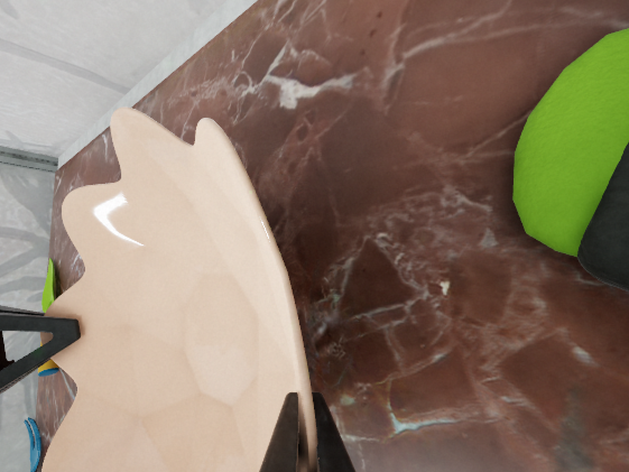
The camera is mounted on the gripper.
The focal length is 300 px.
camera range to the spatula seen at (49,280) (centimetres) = 56.3
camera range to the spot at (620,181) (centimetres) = 9.3
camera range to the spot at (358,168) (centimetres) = 18.0
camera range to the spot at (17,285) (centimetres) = 60.8
